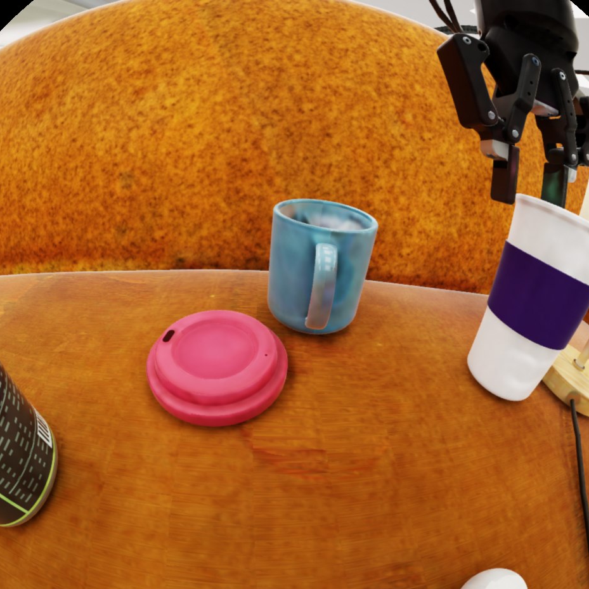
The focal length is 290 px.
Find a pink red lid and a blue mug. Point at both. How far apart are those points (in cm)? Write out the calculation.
Pink red lid: pixel (212, 387), depth: about 15.2 cm
Blue mug: pixel (342, 246), depth: about 18.1 cm
Difference across the image: about 11.4 cm
Depth difference = 18.1 - 15.2 = 2.9 cm
Total distance = sqrt(difference across the image^2 + depth difference^2) = sqrt(11.4^2 + 2.9^2) = 11.8 cm
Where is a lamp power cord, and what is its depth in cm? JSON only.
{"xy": [582, 492], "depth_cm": 12.0}
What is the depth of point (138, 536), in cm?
9.7
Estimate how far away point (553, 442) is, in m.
0.164
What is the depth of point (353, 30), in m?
0.249
